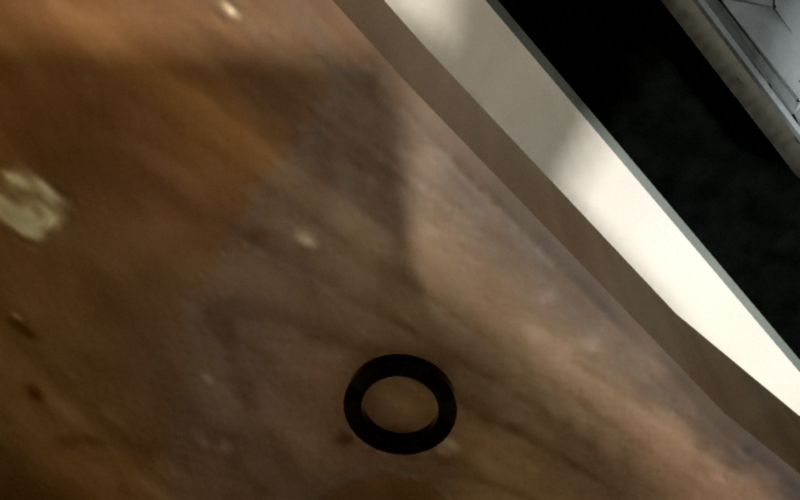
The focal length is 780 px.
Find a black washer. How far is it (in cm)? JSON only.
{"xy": [447, 393], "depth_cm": 13.3}
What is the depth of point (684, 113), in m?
0.858
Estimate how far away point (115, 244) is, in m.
0.129
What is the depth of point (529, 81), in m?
0.864
